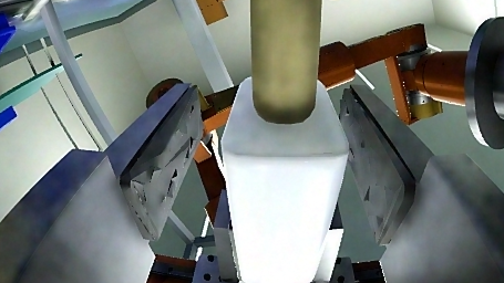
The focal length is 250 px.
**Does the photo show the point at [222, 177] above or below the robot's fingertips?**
below

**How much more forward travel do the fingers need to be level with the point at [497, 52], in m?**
0.155 m

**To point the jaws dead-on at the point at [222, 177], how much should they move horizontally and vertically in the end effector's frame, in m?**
left by 0.072 m and down by 0.212 m

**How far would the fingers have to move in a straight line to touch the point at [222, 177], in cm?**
31.0 cm

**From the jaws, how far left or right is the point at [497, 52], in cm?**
right by 25.7 cm

